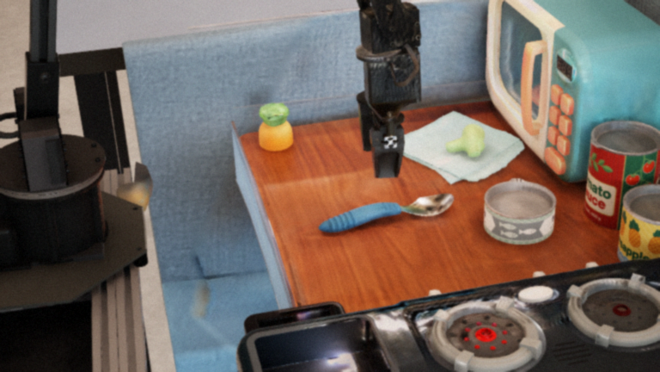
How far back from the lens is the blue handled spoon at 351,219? 1040 mm
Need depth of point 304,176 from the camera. 1134 mm
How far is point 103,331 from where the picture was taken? 883 mm
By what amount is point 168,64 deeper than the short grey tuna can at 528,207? 161 mm
